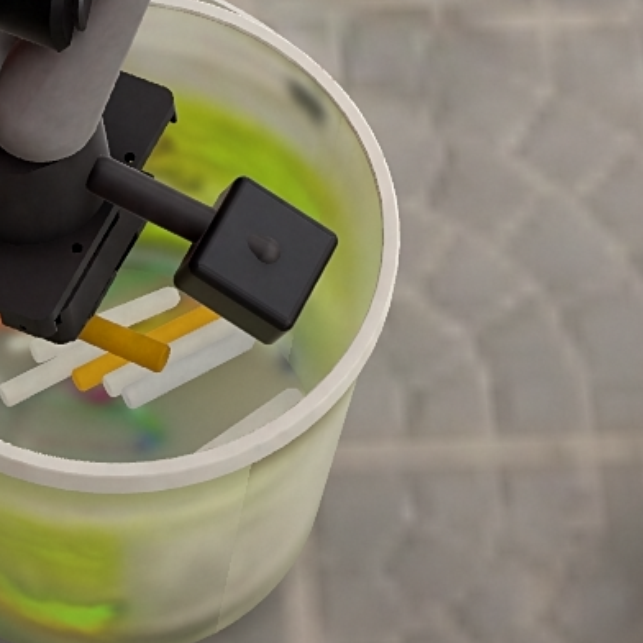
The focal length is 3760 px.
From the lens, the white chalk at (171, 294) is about 1.5 m away.
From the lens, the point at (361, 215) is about 1.3 m away.
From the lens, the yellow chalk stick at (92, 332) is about 1.4 m away.
